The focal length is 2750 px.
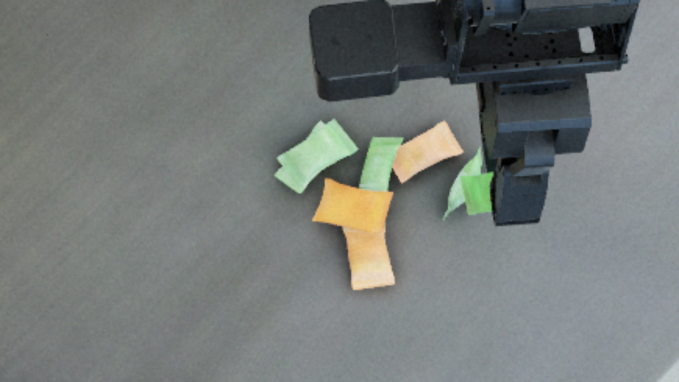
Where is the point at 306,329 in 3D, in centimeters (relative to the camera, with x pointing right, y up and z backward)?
(-2.1, -8.8, -173.7)

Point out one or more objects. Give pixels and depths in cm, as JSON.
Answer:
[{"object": "green candy", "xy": [381, 164], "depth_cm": 175.9}, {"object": "orange candy", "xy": [353, 203], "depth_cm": 175.0}]

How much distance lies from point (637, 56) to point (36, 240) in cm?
40.9

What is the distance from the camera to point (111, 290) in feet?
5.740

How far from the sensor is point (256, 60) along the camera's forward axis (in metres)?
1.805

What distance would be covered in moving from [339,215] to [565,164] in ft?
0.496

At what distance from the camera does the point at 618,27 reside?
149.9cm

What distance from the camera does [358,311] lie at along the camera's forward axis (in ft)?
5.709

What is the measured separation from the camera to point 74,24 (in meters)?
1.818

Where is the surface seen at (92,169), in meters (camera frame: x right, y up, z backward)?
(-0.160, 0.014, -1.780)

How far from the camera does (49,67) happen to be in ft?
5.929

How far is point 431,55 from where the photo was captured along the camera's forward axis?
1498mm

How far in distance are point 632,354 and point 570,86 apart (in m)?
0.257

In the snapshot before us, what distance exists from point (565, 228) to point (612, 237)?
1.19 inches

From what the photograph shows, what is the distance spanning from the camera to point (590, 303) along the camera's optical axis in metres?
1.738
